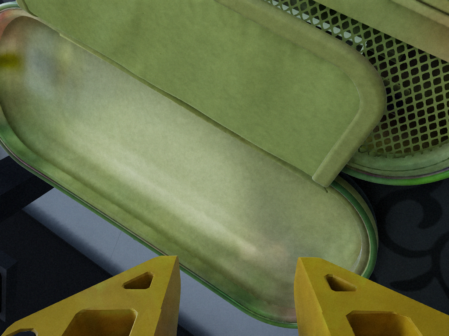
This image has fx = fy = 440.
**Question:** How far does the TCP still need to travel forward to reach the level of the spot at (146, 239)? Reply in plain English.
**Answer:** The approach-axis offset between the TCP and the spot at (146, 239) is 10.3 centimetres.

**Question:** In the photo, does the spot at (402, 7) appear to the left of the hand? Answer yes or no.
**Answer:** no

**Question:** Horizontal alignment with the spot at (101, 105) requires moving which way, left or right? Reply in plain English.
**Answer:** In this image, the spot at (101, 105) sits on the gripper's left.

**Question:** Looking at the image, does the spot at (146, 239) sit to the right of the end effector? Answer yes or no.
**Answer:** no

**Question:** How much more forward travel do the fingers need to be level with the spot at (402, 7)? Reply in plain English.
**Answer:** The forward offset of the spot at (402, 7) from the gripper's fingertips along the tool axis is 7.6 centimetres.

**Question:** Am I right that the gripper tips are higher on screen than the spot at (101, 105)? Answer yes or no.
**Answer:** No.

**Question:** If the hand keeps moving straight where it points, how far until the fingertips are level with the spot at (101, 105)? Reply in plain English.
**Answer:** Only counting the approach direction, the spot at (101, 105) is forward of the fingertip plane by 14.9 centimetres.

